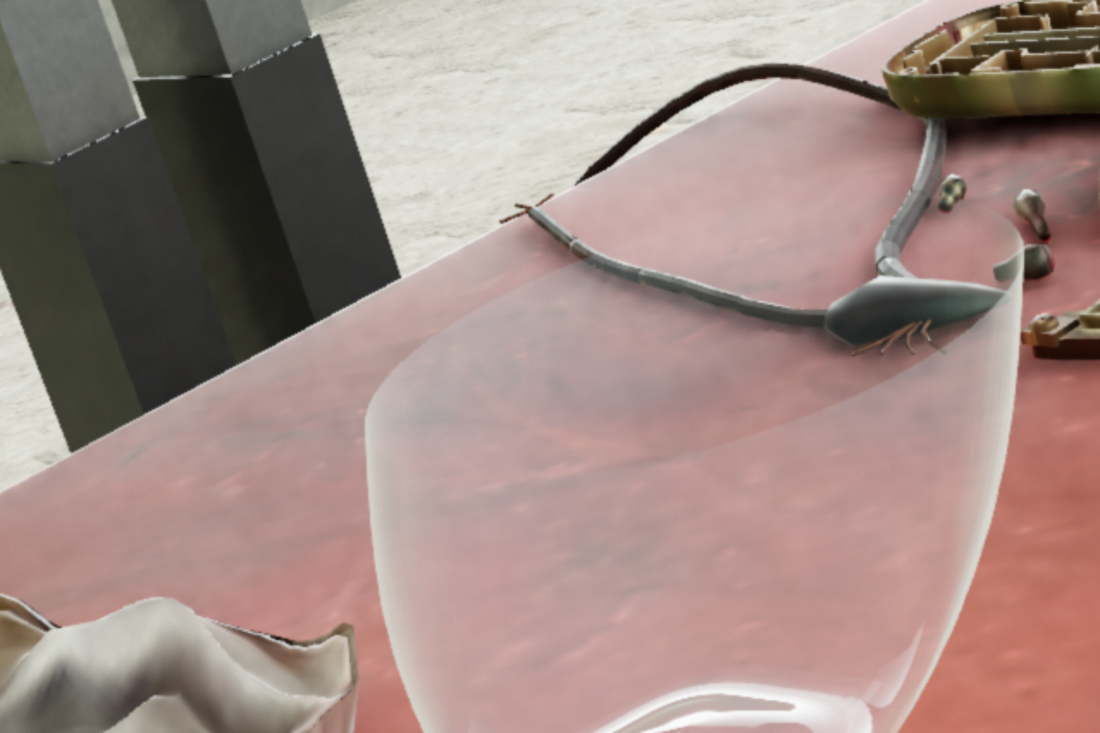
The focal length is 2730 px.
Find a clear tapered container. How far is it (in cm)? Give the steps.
Location: (730, 616)
Edges: (380, 601), (1001, 477)
Size in the image = sqrt((1001 - 380)^2 + (601 - 477)^2) = 633 px
True size: about 8.3 cm
Distance = focal length * true size / size in the image = 2730 * 8.3 / 633 = 35.8 cm
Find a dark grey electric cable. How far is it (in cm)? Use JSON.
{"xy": [735, 74], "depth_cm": 70.8}
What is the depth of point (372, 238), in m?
1.197
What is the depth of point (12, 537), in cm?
58.9
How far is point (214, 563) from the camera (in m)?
0.536
